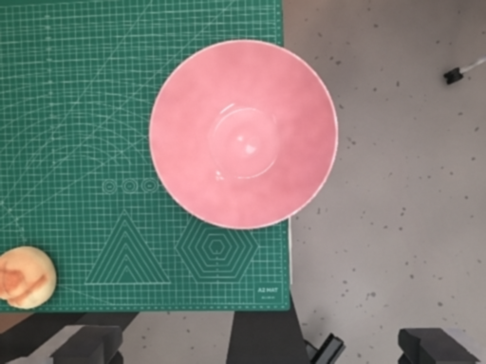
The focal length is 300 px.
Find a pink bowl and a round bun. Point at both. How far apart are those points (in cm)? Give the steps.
Pink bowl: at (244, 146), depth ~ 41.0 cm
Round bun: at (19, 259), depth ~ 39.9 cm
Gap across the image ~ 33.5 cm
Depth gap = 41.0 - 39.9 = 1.1 cm
Distance = sqrt(gap across the image**2 + depth gap**2) = sqrt(33.5**2 + 1.1**2) = 33.5 cm
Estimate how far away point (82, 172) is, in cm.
42.8
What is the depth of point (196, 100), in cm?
37.8
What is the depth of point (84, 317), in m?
0.71
